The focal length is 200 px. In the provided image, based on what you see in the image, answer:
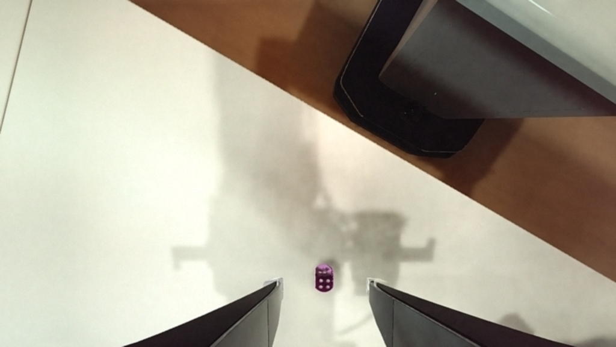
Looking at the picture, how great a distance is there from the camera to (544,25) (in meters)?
0.125

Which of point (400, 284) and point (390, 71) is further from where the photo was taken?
point (390, 71)

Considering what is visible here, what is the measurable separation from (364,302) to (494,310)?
0.316ft

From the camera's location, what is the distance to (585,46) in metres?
0.125

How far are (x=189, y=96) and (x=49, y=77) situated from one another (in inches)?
3.28

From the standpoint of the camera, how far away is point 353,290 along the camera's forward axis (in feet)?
0.489

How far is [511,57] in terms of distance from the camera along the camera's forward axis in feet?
1.079

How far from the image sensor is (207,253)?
144mm

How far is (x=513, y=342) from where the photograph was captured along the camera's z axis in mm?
53

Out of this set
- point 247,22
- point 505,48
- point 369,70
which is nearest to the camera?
point 505,48

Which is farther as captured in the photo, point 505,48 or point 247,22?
point 247,22

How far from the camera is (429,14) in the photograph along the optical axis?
0.341 metres

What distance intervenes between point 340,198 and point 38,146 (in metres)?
0.196

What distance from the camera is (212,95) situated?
0.404ft

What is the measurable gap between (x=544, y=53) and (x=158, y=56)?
0.249 metres

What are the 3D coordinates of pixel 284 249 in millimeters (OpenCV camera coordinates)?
(-16, 53, 143)

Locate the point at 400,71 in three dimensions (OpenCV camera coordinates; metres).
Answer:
(0.252, -0.276, 0.553)
